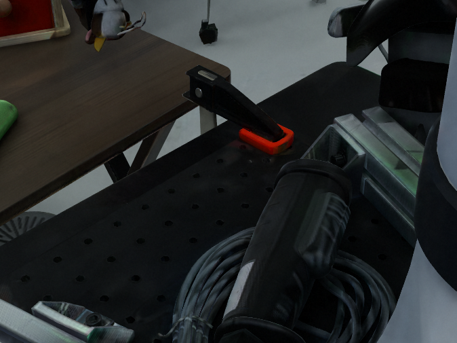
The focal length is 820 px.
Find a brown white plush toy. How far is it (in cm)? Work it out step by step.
Pixel: (111, 11)
Endpoints: (94, 48), (122, 2)
Apparent span = √((122 - 94)² + (48 - 2)²) = 54 px
True span ≈ 5.4 cm
Depth = focal length × true span / apparent span = 820 × 5.4 / 54 = 82.0 cm
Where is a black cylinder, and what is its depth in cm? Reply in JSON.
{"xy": [296, 252], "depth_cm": 46.7}
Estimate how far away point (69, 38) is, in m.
0.962
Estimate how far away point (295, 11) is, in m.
2.576
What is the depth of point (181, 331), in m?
0.478
